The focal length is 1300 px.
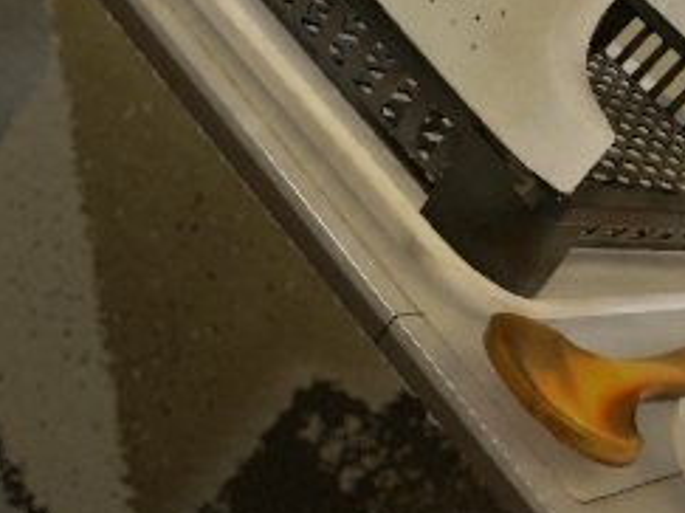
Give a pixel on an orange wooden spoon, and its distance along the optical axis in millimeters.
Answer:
(570, 376), 478 millimeters

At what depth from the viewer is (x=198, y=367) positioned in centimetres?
34.3

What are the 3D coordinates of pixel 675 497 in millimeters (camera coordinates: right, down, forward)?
(123, 89, 474)

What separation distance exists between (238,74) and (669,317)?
245 millimetres

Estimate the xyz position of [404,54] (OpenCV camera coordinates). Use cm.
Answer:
(2.5, -8.0, 51.6)

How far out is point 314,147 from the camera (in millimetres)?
524

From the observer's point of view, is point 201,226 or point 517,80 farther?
point 517,80

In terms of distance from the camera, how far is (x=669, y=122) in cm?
90.6

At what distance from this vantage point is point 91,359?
319 mm

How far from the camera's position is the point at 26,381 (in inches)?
11.78

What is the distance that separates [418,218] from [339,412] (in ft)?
0.461

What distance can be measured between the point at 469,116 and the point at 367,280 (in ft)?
0.271

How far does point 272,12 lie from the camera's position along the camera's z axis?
58.6 cm

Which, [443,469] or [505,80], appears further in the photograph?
[505,80]

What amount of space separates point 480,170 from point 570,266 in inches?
4.56

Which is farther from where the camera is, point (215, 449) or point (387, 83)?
point (387, 83)

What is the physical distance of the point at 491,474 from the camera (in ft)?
1.410

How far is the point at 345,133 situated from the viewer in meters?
0.512
